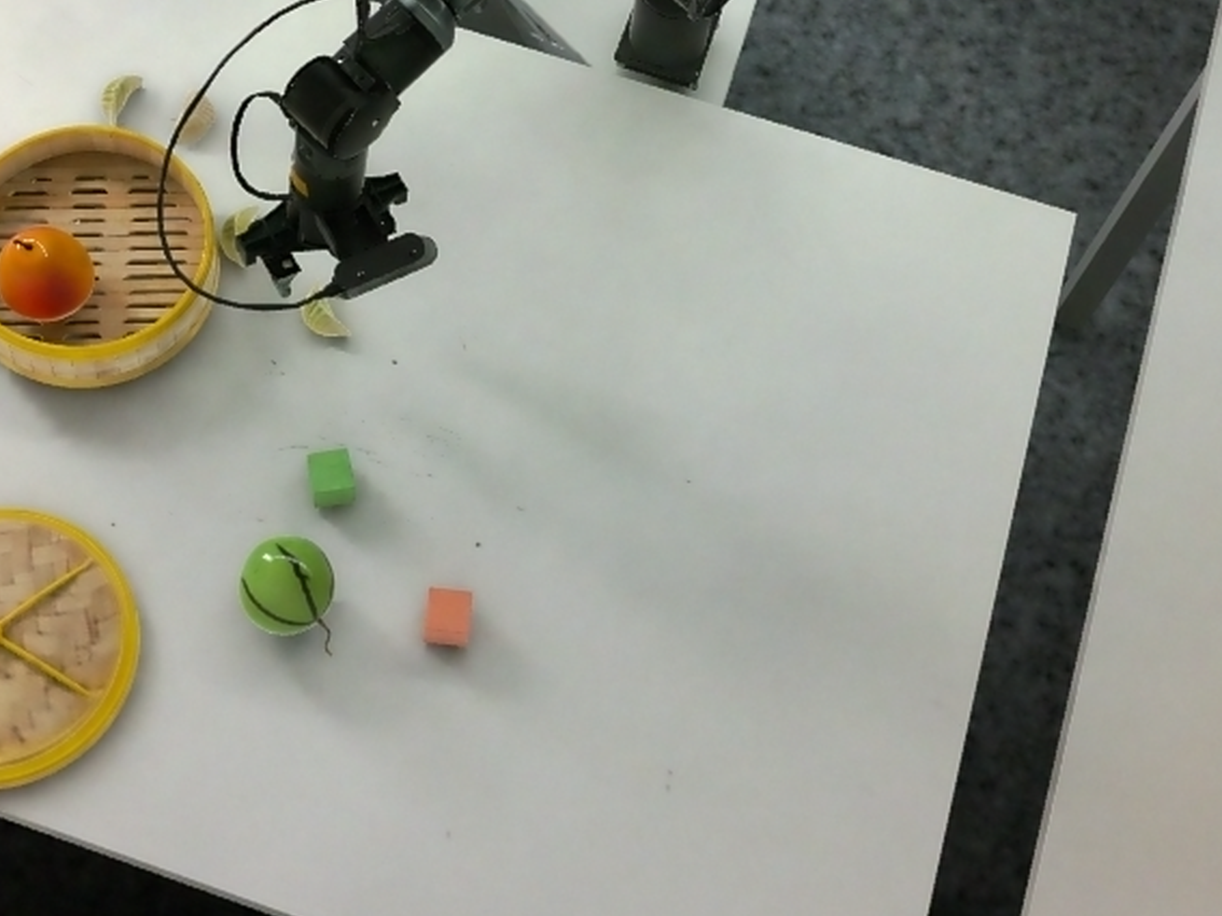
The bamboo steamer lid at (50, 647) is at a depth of 5 feet.
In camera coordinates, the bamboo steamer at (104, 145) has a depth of 6 feet.
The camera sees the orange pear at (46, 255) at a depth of 6 feet.
